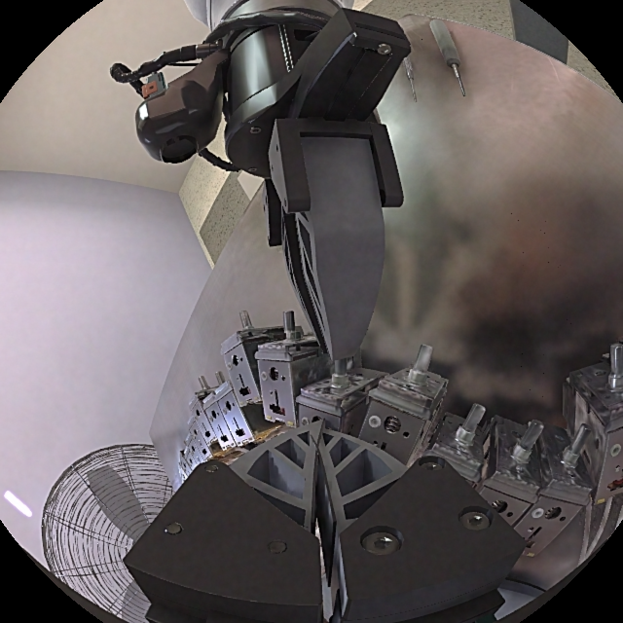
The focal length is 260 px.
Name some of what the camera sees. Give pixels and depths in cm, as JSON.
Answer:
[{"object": "grey screwdriver", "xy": [450, 56], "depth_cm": 9.5}, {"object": "box-shaped module", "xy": [209, 403], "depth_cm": 16.0}]

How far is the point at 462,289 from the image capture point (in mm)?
124

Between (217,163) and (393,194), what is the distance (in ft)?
0.473

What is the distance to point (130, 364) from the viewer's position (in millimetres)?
1023

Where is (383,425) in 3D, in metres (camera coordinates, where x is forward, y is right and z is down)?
(0.085, 0.026, 0.041)

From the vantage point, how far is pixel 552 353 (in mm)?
92

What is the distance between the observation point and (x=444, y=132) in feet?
0.393

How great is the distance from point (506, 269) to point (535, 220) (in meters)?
0.034

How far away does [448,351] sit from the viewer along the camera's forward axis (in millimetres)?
130

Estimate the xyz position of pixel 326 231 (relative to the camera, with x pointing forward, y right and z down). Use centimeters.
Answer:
(7.6, 0.5, -2.4)

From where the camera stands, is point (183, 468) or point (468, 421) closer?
point (468, 421)

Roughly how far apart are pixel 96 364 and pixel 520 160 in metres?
1.411

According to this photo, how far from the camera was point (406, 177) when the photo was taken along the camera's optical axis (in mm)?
140

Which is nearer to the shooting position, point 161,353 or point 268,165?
point 268,165

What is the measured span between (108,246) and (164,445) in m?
1.595

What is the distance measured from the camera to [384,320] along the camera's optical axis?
0.506 feet

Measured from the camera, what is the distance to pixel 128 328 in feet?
3.732

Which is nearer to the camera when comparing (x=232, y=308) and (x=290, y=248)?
(x=290, y=248)
